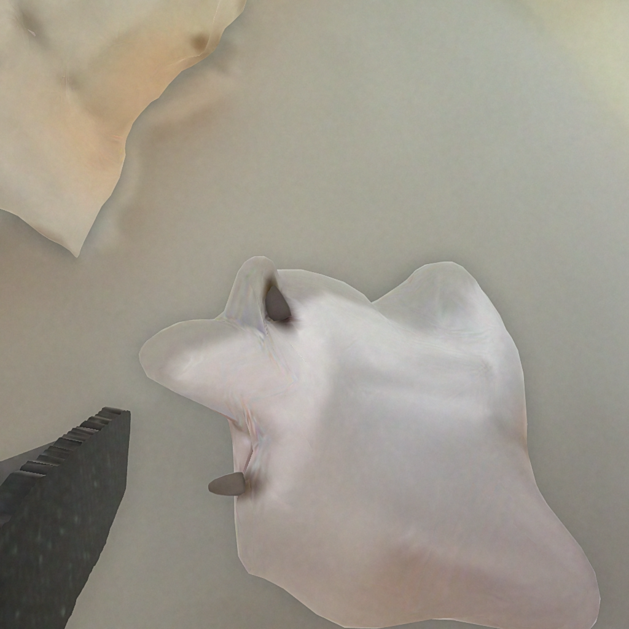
**Question:** am i right that the spot at x=24, y=487 is further from camera than the spot at x=516, y=408
**Answer:** no

**Question:** the camera and the spot at x=43, y=180 less than 0.05 m apart?
**Answer:** no

**Question:** Give me the direct distance from the spot at x=24, y=487 to the spot at x=523, y=489. Report lengths in m. Digits only.
**Answer:** 0.054

**Question:** Distance from the spot at x=456, y=343 to the spot at x=40, y=68? Report lengths in m. Digits only.
**Answer:** 0.096

**Question:** From the camera's point of view, is the spot at x=36, y=164 more than 0.3 m away?
**Answer:** no

